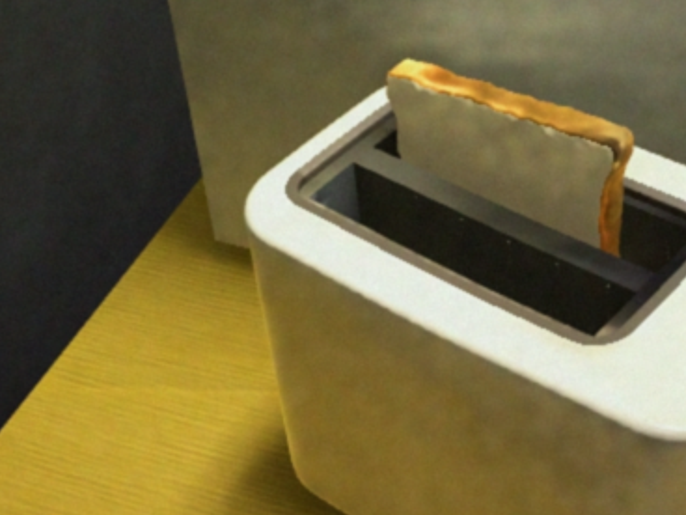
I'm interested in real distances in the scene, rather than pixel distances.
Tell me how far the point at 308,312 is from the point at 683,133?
0.181 metres

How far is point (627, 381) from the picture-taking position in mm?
492

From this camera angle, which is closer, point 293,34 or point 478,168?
point 478,168

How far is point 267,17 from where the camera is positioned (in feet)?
2.228

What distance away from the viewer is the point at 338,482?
2.109 feet

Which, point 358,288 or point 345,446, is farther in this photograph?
point 345,446

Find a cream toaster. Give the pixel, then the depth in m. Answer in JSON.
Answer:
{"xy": [457, 403], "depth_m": 0.538}

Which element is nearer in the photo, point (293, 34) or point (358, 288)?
point (358, 288)

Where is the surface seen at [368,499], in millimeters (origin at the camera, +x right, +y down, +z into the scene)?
(11, 103, 633)

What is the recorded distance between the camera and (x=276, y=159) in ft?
2.418

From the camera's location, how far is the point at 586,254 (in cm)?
54.7

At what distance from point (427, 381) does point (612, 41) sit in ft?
0.557

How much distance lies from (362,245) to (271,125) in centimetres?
18.1

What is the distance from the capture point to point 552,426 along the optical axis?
507mm

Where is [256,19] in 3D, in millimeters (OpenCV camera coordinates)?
(-40, -109, 683)

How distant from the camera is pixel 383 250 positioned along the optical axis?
55.4 cm

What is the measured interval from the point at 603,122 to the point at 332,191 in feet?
0.385

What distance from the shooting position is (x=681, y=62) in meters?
0.600
